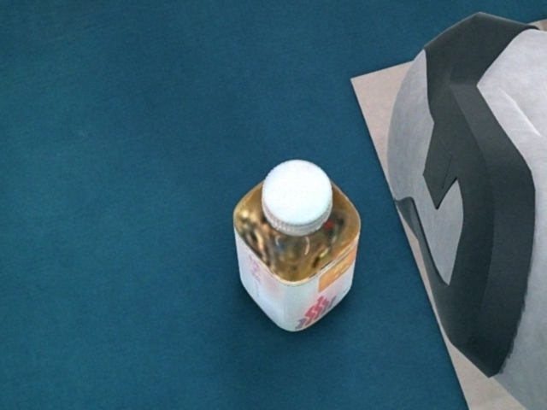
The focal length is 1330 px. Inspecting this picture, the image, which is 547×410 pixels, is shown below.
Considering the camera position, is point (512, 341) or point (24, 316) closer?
point (512, 341)

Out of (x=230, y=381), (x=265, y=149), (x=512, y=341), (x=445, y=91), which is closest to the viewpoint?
(x=512, y=341)

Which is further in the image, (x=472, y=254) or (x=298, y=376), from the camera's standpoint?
(x=298, y=376)

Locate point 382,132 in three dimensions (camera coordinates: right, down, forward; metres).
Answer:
(0.077, -0.051, 0.942)

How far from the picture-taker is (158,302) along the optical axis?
0.905 m

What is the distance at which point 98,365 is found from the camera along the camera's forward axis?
89.1 centimetres

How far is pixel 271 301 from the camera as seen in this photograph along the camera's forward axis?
844 millimetres

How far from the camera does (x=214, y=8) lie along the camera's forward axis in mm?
982

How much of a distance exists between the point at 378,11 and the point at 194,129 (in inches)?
6.39

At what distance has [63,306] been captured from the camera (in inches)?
35.65

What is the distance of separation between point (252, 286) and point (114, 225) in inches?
4.77

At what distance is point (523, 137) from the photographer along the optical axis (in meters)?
0.410

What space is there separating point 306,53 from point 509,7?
0.154 meters

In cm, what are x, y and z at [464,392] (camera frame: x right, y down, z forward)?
(12.6, 12.3, 87.8)

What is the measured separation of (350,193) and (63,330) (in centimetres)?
21.9

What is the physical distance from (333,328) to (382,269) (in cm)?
5.3

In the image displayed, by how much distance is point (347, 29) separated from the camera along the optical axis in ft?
3.195

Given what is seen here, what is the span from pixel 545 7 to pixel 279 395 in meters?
0.347

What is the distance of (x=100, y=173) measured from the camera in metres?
0.938

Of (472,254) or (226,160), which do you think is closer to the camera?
(472,254)

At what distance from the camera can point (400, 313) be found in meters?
0.900

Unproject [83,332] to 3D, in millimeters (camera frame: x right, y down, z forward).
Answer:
(-128, 86, 899)

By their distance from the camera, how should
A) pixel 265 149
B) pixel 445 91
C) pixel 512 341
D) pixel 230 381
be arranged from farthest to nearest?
pixel 265 149, pixel 230 381, pixel 445 91, pixel 512 341
